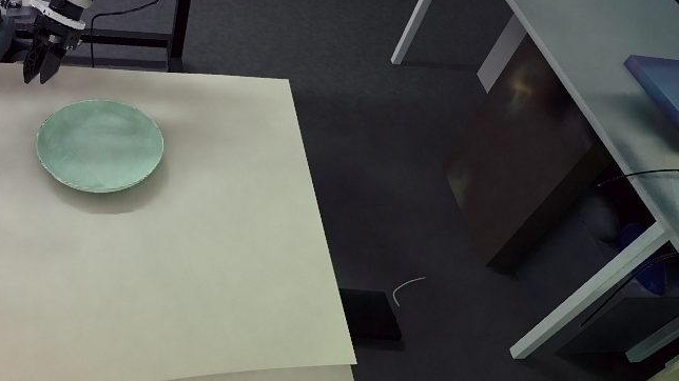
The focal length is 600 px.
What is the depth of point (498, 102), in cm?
197.5
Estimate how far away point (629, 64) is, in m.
1.721
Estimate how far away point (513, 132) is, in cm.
188.7
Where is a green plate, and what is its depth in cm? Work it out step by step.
Location: (115, 138)
Edges: (35, 146), (163, 146)
Span in pixels = 163 - 35 = 128 px
Physical span ~ 19.1 cm
Depth = focal length * physical span / span in pixels = 600 * 19.1 / 128 = 89.5 cm
